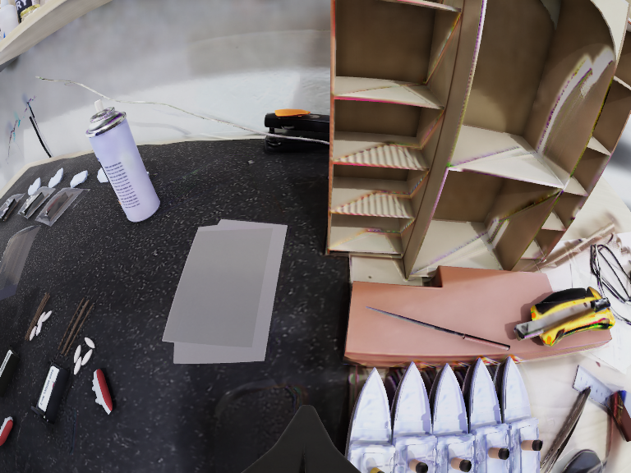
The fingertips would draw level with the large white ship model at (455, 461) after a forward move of 0.9 inches.
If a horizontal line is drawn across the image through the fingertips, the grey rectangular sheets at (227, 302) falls above it.
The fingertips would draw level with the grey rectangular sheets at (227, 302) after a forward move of 6.2 inches.
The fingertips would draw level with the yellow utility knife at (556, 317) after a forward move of 3.5 inches.
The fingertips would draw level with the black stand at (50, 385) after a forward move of 2.6 inches.
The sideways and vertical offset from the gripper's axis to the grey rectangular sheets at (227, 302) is 3.1 inches left and 0.6 inches down.
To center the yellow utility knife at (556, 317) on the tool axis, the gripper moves 8.7 inches right and 0.7 inches down.
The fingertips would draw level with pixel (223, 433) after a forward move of 2.7 inches.
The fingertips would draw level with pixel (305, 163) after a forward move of 13.4 inches.
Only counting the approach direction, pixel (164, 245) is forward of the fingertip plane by 8.6 inches.
